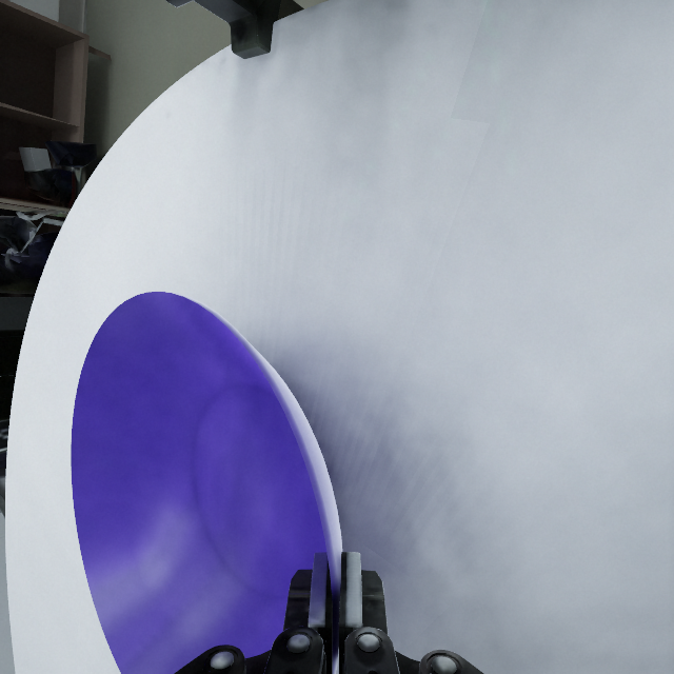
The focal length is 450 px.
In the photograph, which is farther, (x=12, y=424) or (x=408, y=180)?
(x=12, y=424)

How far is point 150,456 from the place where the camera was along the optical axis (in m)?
0.264

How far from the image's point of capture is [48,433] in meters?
0.447

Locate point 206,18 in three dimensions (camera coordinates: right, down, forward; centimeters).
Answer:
(-42.8, -104.9, 147.3)

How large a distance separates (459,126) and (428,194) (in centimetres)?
2.5

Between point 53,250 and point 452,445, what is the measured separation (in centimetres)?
41.7

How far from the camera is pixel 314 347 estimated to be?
0.213 m

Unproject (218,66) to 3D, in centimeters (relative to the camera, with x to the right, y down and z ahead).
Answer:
(-6.6, -15.2, 25.1)

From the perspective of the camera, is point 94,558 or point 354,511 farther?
point 94,558

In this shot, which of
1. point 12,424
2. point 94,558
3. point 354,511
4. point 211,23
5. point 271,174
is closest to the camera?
point 354,511

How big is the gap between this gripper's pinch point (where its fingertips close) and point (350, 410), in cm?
6.9

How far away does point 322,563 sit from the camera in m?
0.144

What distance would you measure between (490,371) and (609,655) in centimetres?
9.4

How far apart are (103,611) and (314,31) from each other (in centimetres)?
31.4

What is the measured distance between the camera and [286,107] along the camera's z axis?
0.218 meters

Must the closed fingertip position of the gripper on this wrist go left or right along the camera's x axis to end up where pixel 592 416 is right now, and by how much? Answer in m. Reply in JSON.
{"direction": "right", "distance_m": 0.080}

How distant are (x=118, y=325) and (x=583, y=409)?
0.675ft

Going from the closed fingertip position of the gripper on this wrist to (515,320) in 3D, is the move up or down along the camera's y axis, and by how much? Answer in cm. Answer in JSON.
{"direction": "up", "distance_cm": 9.0}

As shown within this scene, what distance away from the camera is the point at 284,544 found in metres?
0.217

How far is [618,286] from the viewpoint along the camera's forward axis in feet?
0.438

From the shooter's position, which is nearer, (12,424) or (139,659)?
(139,659)

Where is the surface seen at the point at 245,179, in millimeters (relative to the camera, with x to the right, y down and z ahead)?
(-49, -84, 240)

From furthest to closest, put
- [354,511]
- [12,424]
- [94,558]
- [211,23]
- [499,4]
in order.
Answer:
[211,23] → [12,424] → [94,558] → [354,511] → [499,4]

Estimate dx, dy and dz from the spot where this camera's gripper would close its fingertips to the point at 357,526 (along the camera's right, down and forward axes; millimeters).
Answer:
(10, 0, 46)

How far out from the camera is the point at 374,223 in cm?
18.8

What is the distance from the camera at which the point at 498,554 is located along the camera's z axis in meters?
0.160

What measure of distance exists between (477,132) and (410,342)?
0.081 metres
